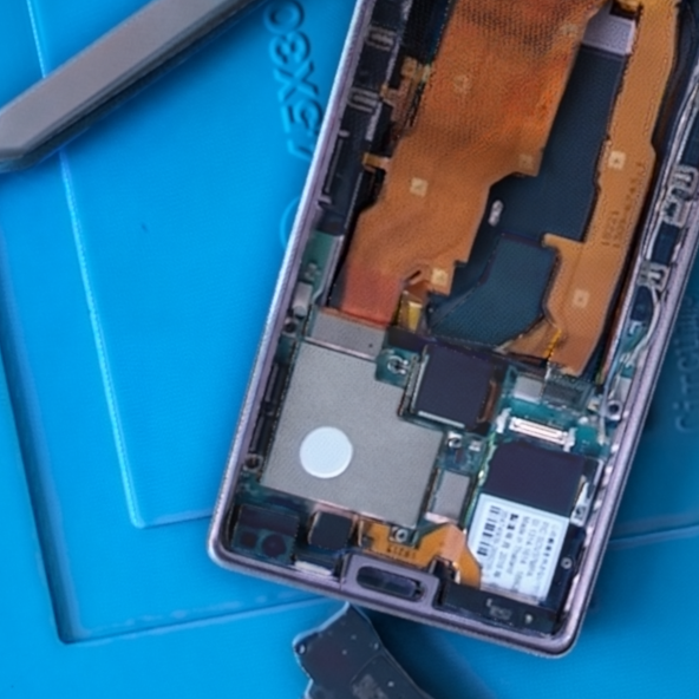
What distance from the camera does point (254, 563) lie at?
0.626 feet

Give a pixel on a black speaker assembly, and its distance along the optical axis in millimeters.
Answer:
(333,653), 197 millimeters

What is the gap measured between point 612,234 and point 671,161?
0.053 feet

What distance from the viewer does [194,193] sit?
0.21 m

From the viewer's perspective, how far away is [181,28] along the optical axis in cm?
20.2

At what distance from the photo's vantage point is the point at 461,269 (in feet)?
0.68

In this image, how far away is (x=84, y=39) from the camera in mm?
209

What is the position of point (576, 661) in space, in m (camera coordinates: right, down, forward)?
(0.044, 0.061, 0.206)

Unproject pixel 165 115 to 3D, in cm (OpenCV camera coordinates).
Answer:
(-3.5, -4.4, 20.9)

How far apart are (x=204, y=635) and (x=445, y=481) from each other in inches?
2.19

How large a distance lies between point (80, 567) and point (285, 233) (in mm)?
76

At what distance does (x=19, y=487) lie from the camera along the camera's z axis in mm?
201

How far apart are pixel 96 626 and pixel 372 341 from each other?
7.7cm

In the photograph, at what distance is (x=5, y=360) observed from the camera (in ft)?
0.67

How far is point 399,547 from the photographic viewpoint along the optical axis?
0.637 ft

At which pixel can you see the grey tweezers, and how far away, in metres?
(56, 95), 0.198 metres
